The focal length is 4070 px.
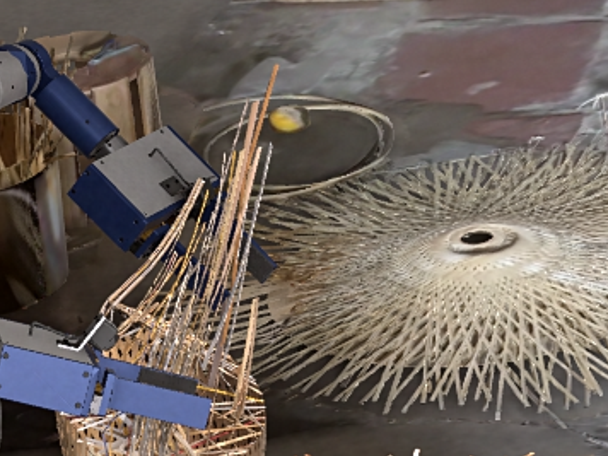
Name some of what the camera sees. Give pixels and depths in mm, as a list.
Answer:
- pale hoop rings (340, 105): 4960 mm

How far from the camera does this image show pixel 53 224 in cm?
455.0

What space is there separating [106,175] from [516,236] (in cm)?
64.7

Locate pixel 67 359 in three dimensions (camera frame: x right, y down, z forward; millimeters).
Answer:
(-195, 108, 3364)

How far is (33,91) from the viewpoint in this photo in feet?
13.30

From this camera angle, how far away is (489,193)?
4.66 m

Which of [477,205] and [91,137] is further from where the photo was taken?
[477,205]

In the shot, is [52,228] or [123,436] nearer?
[123,436]

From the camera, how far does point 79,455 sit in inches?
159.53

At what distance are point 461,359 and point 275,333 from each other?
0.769 ft

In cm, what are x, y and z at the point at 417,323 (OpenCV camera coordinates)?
(12.1, 10.2, 434.5)

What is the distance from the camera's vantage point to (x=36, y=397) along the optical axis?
132.41 inches

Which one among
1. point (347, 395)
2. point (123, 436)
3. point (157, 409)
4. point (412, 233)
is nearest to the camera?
point (157, 409)

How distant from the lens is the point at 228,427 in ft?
13.01

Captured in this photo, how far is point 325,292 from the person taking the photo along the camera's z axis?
4462mm

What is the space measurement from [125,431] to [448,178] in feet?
2.98

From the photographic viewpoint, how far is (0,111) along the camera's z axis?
463.6 centimetres

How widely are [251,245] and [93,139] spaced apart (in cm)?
19.0
